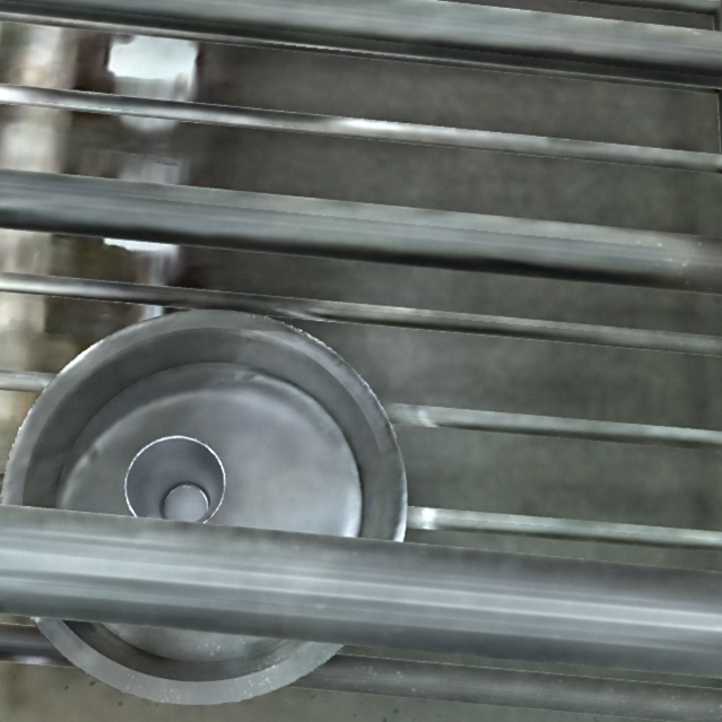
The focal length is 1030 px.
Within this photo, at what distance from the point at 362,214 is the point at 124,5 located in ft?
0.326

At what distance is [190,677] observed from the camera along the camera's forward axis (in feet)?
2.144

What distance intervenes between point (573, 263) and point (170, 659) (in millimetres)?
482

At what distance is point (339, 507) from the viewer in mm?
726

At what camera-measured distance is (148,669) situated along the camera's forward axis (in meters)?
0.655

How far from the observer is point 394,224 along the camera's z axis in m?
0.294

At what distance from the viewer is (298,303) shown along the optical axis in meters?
0.778

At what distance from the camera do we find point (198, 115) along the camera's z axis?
82.8 cm

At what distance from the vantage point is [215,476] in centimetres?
67.0

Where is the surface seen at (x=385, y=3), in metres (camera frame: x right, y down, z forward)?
(0.008, -0.109, 0.318)

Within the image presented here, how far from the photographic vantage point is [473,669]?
2.292ft

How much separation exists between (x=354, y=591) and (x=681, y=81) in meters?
0.195

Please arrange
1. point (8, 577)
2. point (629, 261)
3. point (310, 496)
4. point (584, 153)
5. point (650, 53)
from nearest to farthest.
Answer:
point (8, 577)
point (629, 261)
point (650, 53)
point (310, 496)
point (584, 153)

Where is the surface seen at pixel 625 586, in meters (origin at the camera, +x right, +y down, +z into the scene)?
(0.065, 0.055, 0.252)

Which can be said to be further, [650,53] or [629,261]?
[650,53]

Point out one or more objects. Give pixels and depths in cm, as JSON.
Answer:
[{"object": "small steel cup", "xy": [159, 489], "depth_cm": 70.3}, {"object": "steel drying rack", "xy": [275, 600], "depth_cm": 24.5}]

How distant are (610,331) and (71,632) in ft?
1.447

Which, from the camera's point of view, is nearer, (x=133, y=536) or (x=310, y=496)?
(x=133, y=536)
